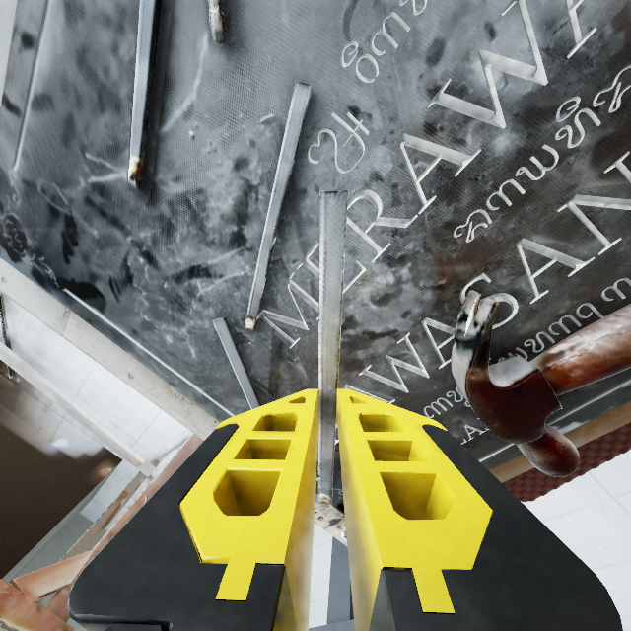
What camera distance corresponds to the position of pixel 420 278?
5.28 inches

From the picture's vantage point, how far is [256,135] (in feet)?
0.404

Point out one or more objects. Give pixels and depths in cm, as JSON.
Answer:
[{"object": "long chisel", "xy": [231, 341], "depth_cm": 16.5}, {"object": "steel chisel", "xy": [330, 231], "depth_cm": 7.0}]

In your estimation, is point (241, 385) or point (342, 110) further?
point (241, 385)

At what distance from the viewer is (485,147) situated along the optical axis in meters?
0.110

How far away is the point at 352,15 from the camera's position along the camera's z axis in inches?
4.03

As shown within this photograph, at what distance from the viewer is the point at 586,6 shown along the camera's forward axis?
3.59 inches

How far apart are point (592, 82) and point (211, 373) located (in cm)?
25.8

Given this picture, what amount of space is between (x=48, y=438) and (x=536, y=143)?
2.046 meters

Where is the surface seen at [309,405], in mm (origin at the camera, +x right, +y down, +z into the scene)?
(-2, 29, 74)

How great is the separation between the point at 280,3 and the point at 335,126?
0.054m

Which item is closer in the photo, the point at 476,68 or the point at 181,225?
the point at 476,68

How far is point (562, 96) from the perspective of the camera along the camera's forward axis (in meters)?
0.101

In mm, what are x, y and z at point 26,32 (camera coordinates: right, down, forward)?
(-154, -151, 124)

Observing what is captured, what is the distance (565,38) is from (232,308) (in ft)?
0.666

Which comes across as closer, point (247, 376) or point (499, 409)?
point (499, 409)

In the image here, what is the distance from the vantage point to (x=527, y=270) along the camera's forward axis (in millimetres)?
125

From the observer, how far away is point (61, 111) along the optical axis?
13.4 cm
